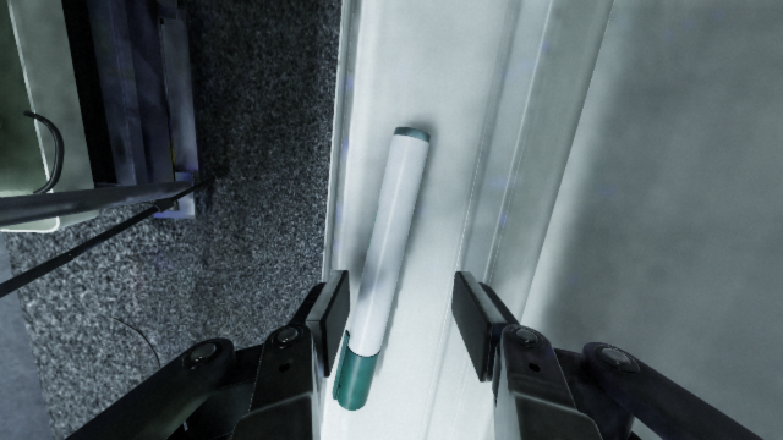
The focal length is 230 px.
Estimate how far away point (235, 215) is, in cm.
71.7
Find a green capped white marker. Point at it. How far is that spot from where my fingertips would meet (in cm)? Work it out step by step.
Where the fingertips would meet: at (400, 288), depth ~ 11.1 cm
Green capped white marker: at (389, 251), depth ~ 10.4 cm
Ahead = object depth - fingertip depth = 10.4 - 11.1 = -0.7 cm
Right of the fingertips ~ -0.5 cm
Down from the fingertips ~ -1.8 cm
Straight-line distance = sqrt(ahead**2 + right**2 + down**2) = sqrt((-0.7)**2 + (-0.5)**2 + (-1.8)**2) = 2.0 cm
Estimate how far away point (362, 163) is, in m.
0.11
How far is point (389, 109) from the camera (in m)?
0.10
